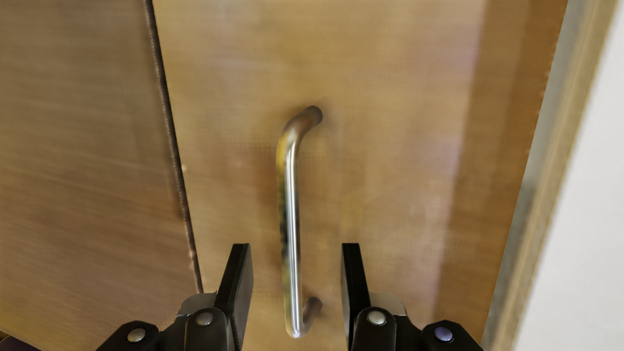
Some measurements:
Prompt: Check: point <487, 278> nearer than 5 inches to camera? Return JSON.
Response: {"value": false}

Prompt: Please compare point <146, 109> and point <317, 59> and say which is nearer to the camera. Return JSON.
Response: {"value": "point <317, 59>"}

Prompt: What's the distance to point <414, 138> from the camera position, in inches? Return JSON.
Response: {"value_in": 5.7}

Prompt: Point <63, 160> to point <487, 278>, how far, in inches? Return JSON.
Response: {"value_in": 9.5}

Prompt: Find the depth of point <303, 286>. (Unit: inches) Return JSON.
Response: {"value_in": 7.9}

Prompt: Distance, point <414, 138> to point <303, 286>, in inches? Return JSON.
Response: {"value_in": 3.9}

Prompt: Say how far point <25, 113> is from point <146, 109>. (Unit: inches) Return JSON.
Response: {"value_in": 3.9}

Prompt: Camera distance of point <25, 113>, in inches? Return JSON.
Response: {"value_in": 9.2}

